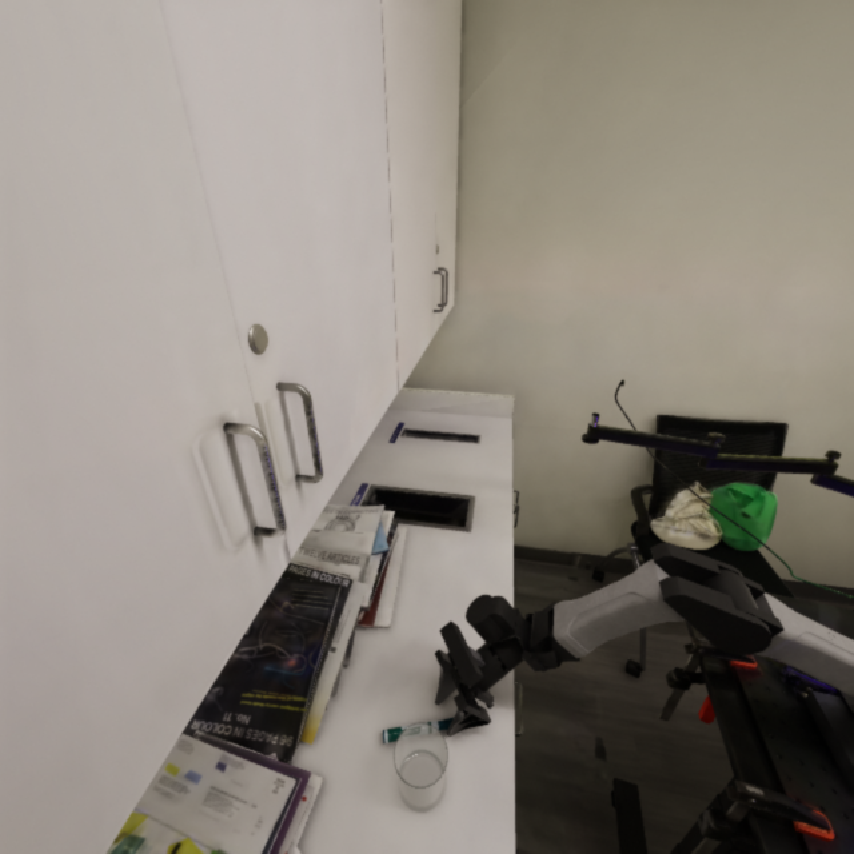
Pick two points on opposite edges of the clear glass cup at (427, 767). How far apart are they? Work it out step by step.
Real span: about 8.2 cm
Edges: (394, 767), (447, 767)
Apparent span = 447 - 394 = 53 px
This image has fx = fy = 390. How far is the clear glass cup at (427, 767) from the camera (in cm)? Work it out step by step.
Distance = focal length * real span / apparent span = 390 * 8.2 / 53 = 60.3 cm
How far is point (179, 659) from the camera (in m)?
0.263
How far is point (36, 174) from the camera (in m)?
0.162
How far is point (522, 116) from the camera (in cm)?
125.7
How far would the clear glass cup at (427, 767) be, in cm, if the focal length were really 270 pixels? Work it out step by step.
Distance = focal length * real span / apparent span = 270 * 8.2 / 53 = 41.8 cm
